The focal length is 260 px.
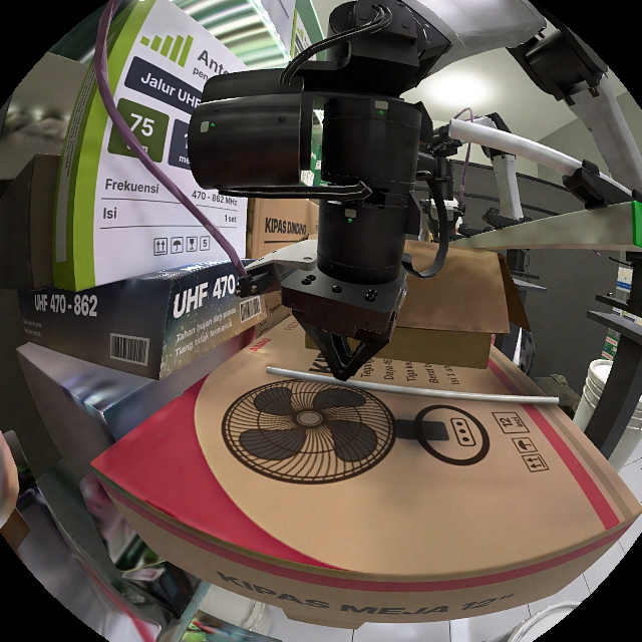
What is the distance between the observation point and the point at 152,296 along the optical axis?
5.88 inches

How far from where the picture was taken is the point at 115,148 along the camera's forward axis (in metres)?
0.112

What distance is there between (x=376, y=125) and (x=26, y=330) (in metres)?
0.448

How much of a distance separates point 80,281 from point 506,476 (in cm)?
29.0

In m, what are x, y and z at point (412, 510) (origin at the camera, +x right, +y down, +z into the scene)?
(0.047, 0.096, 0.105)

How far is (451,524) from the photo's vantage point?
3.63 inches

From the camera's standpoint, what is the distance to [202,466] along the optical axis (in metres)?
0.128

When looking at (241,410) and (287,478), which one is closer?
(287,478)

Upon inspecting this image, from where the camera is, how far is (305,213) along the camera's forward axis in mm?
536

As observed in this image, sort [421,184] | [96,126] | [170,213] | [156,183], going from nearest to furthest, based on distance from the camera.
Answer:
[96,126] < [156,183] < [170,213] < [421,184]

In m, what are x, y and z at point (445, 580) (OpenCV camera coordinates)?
(0.056, 0.116, 0.068)

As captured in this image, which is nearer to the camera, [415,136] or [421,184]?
[415,136]

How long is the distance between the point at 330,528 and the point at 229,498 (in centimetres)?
5.4

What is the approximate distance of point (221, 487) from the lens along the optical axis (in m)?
0.116

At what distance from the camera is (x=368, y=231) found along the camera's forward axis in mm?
134

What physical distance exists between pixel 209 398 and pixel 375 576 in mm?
180

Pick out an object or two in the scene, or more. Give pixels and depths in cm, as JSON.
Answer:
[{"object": "light grey rod", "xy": [287, 374], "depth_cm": 24.6}, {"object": "silver frame bar", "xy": [607, 232], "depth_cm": 4.9}]

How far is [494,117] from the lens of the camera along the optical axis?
0.432m
